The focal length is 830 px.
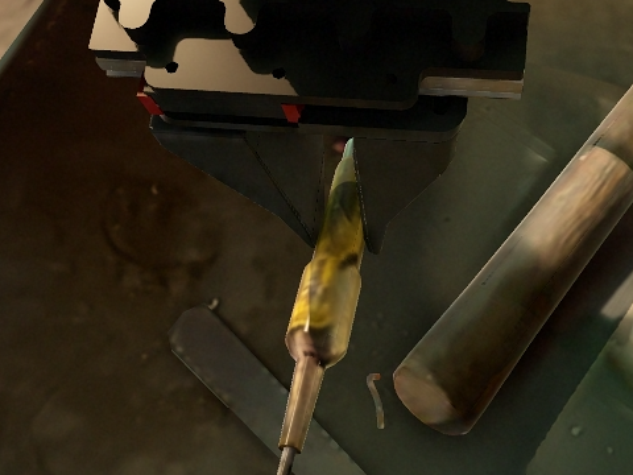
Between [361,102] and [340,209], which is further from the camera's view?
[340,209]

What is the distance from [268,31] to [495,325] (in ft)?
0.64

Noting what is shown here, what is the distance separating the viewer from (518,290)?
0.32 meters

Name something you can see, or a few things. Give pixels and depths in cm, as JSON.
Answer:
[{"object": "yellow screwdriver", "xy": [325, 337], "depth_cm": 20.6}, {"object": "brown wooden handle", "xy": [525, 276], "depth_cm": 32.7}, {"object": "grey blade", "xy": [190, 341], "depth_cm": 34.9}]

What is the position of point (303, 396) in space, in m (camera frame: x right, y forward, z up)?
(-0.003, 0.201, -0.039)

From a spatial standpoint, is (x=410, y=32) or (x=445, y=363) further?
(x=445, y=363)

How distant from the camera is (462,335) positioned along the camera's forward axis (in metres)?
0.31

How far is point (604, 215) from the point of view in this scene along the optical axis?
0.35 meters

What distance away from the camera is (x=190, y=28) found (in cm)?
15.4

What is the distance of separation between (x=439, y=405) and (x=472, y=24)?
19.8 cm

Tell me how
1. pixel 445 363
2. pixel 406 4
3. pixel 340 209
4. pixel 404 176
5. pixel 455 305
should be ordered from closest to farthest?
pixel 406 4 < pixel 404 176 < pixel 340 209 < pixel 445 363 < pixel 455 305

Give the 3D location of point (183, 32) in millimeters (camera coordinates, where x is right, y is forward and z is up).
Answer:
(-24, 154, 38)

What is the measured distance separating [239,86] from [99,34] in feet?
0.10

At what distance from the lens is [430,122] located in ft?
0.50

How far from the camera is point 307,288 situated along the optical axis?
0.705 ft

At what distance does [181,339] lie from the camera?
0.35 metres

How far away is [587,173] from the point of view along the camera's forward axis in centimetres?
35.4
